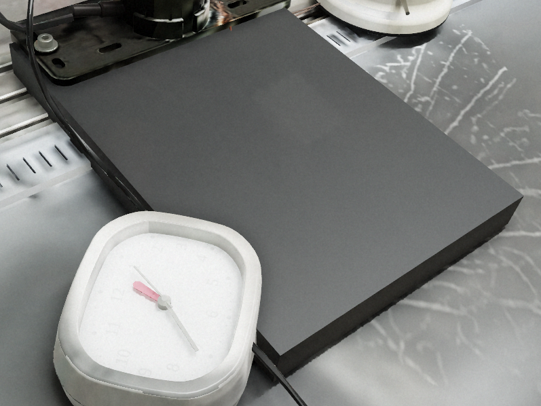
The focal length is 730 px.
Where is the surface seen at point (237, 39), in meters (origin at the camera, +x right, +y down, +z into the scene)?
(-0.024, -0.116, 0.517)

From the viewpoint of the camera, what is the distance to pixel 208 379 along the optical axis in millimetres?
324

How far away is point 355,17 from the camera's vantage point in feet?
1.86

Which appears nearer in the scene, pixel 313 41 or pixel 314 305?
pixel 314 305

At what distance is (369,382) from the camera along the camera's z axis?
14.94 inches

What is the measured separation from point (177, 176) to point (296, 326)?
11.7 cm

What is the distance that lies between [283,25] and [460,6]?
18.7 cm

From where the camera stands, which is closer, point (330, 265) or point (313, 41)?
point (330, 265)

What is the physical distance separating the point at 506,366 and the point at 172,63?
0.28m

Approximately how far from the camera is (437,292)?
16.73 inches

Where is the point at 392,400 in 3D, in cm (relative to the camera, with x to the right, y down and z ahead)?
(6.2, 10.1, 37.4)

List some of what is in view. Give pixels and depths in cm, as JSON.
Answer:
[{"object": "small white alarm clock", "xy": [176, 316], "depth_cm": 34.5}]

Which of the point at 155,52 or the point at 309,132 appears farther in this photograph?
the point at 155,52

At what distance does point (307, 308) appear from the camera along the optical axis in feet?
1.21

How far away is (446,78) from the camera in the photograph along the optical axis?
22.32 inches

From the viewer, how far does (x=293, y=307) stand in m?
0.37

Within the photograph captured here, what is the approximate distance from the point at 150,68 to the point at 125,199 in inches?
4.06

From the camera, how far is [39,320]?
0.38 m
